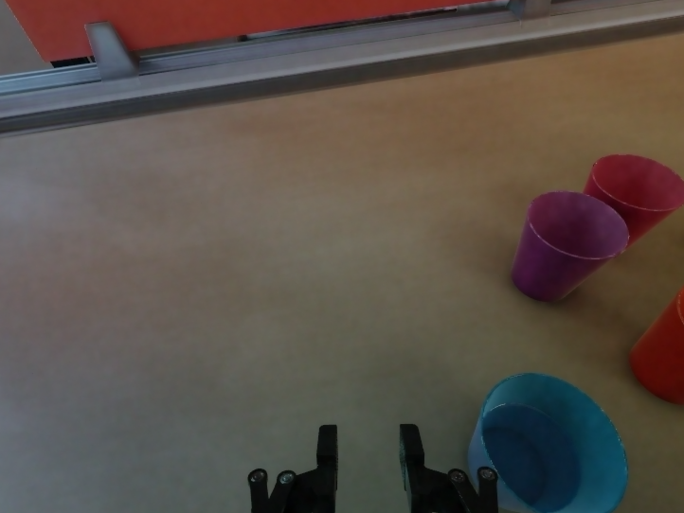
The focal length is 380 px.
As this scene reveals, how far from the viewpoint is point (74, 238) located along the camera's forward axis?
0.422 m

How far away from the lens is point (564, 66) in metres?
0.619

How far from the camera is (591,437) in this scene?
224 millimetres

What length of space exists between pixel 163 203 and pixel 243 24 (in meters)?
0.306

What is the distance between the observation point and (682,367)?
25.7cm

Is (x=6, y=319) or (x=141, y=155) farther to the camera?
(x=141, y=155)

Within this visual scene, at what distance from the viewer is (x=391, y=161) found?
1.591 feet

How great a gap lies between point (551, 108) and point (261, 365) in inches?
21.03

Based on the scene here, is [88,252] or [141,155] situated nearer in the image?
[88,252]

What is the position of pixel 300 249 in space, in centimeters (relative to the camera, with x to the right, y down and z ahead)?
(-4.4, -0.8, 40.0)

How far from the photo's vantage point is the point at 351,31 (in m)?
0.611

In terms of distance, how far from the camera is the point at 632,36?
0.677m

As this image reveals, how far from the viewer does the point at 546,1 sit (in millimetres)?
609

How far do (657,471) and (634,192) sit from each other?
24.4cm

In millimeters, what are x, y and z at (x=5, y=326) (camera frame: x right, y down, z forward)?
(-319, 66, 356)

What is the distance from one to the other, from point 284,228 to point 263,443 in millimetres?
219

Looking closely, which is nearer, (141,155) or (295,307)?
(295,307)
